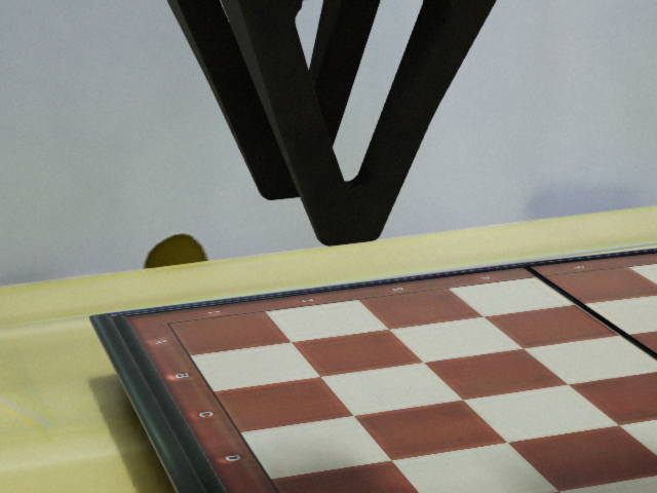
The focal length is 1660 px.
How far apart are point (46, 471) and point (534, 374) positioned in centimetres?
15.6

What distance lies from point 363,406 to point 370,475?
0.165 feet

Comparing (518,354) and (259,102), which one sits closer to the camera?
(259,102)

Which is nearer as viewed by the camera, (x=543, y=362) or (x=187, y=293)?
(x=543, y=362)

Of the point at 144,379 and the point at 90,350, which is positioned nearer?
the point at 144,379

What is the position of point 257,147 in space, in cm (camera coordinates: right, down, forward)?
(-1.8, -2.5, 42.1)

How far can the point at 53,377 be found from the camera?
604mm

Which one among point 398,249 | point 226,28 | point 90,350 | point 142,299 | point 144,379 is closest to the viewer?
point 226,28

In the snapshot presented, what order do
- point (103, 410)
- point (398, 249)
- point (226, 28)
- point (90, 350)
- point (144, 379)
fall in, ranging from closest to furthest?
point (226, 28) < point (144, 379) < point (103, 410) < point (90, 350) < point (398, 249)

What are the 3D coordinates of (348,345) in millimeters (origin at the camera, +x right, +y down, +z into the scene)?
(7, 33, 551)

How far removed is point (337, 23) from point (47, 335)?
270 mm

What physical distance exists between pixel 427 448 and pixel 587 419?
0.166 feet

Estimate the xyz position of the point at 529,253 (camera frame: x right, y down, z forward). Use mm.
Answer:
(90, 3, 742)

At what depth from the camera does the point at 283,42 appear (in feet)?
1.163

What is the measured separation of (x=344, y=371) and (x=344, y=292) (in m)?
0.082

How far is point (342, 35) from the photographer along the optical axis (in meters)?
0.423

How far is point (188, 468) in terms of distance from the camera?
45.9 centimetres

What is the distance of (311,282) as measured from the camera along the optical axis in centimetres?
70.7

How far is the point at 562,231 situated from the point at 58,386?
0.919ft

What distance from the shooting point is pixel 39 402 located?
58.0 centimetres

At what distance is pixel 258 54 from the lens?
0.355 m

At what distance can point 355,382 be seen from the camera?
518 millimetres

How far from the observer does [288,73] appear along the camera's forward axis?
0.360 metres
